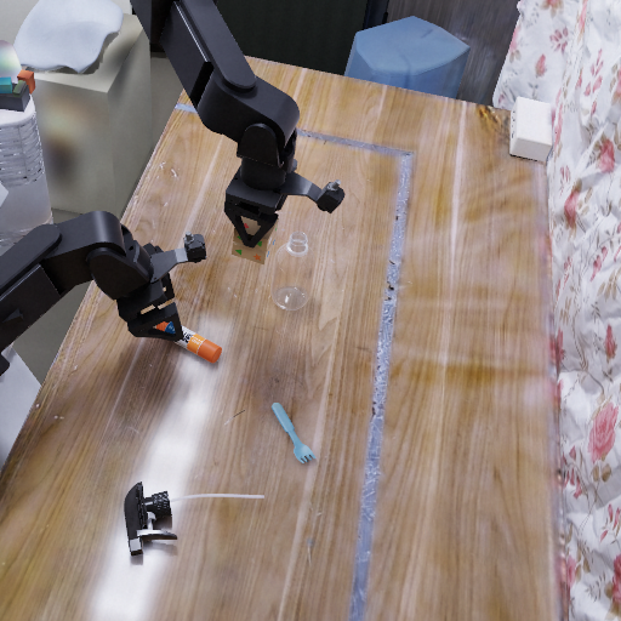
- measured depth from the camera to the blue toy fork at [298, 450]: 113 cm
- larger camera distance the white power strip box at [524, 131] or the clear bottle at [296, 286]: the white power strip box
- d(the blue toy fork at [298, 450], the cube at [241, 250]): 29 cm
